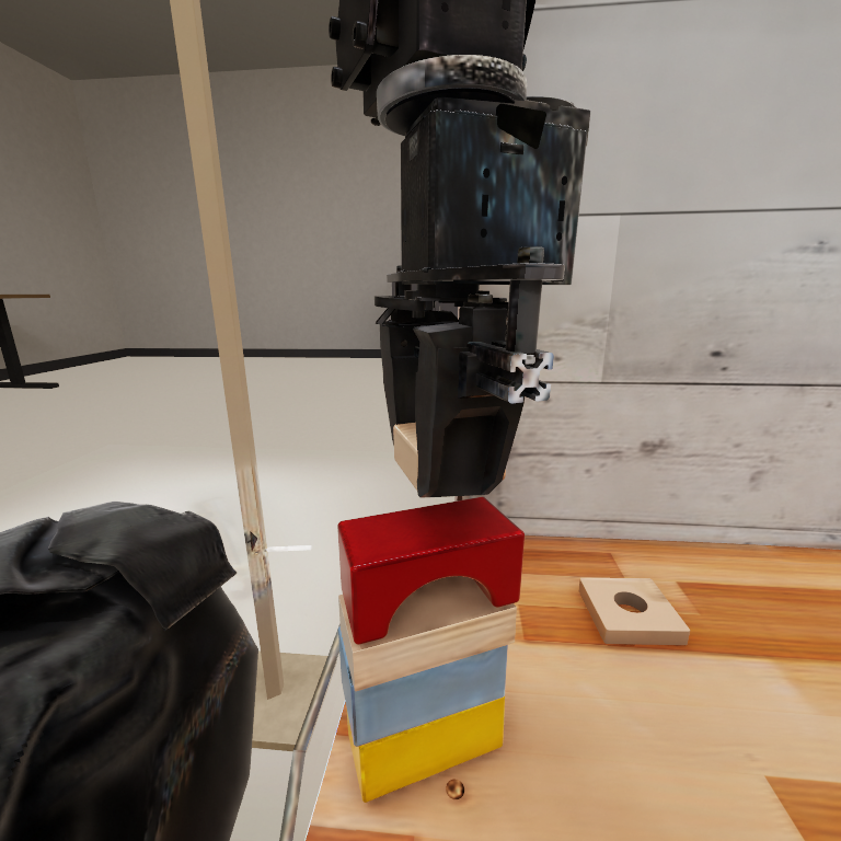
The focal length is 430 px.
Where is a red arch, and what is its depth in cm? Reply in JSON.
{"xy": [441, 534], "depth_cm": 14.7}
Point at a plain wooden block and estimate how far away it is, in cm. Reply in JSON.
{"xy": [407, 436], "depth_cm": 14.1}
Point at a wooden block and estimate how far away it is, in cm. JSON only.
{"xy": [608, 597], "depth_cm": 25.2}
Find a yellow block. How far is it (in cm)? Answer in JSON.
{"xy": [388, 770], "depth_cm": 15.9}
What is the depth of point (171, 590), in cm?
23.6
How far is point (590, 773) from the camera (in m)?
0.170
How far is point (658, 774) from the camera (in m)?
0.169
